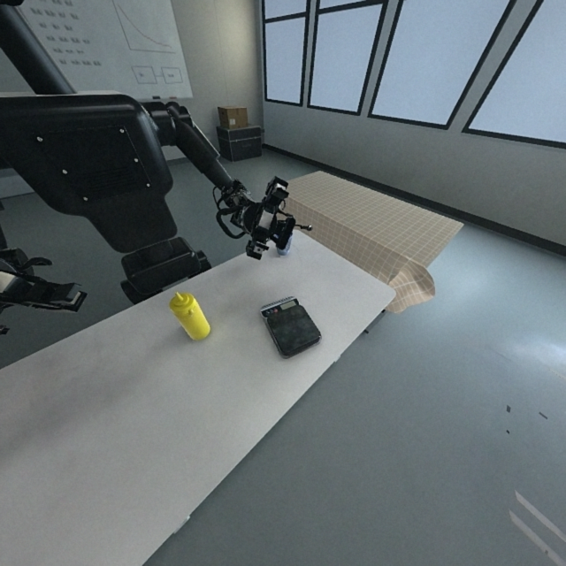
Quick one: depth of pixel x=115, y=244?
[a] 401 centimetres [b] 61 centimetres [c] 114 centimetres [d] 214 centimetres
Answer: [b]
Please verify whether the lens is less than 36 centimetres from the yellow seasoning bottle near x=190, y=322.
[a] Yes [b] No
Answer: [b]
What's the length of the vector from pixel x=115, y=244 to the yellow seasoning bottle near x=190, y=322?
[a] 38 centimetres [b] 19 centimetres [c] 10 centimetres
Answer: [a]
